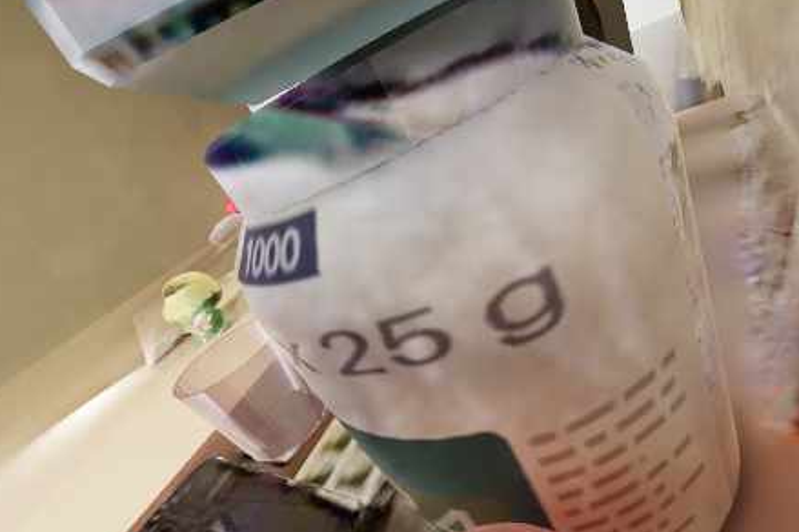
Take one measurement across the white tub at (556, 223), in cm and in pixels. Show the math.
Real size ≈ 9.5 cm
Edges: (362, 448), (703, 266)
Size in pixels = √((703 - 362)² + (448 - 266)²) = 387 px
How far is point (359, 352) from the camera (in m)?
0.084
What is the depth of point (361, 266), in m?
0.075
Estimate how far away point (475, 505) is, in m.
0.108
